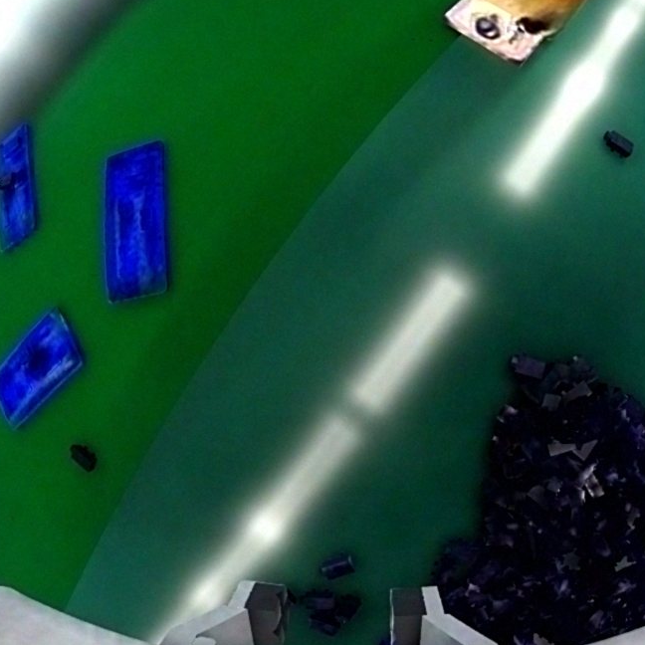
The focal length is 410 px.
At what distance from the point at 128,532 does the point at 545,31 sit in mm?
280

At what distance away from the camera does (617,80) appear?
12.8 cm

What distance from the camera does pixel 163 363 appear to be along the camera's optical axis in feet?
0.50

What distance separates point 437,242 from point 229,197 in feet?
0.26

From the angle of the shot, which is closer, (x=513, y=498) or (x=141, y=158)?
(x=513, y=498)

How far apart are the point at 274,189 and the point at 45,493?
18.0cm

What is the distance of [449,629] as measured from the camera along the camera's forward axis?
8.4 centimetres

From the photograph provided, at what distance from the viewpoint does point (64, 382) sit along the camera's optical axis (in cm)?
15.9

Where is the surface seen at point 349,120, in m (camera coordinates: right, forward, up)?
(0.009, 0.146, 0.078)

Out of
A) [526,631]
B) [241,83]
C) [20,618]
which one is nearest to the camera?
[20,618]

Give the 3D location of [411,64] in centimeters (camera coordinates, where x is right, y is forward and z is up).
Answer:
(3.4, 14.3, 10.6)

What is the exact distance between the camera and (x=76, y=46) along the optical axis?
164 millimetres

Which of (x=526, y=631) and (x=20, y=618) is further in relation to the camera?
(x=526, y=631)

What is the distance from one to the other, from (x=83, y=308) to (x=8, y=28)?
0.23m

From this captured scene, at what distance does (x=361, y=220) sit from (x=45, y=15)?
0.26m

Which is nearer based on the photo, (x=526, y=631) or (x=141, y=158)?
(x=526, y=631)

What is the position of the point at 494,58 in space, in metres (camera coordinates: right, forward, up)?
(0.068, 0.135, 0.110)

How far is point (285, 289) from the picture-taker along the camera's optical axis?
14.3 centimetres

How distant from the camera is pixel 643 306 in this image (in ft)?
0.42

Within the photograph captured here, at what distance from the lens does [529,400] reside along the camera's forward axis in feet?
0.43

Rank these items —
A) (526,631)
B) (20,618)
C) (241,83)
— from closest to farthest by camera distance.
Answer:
(20,618), (526,631), (241,83)

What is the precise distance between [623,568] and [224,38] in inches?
11.06

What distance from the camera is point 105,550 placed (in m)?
0.15
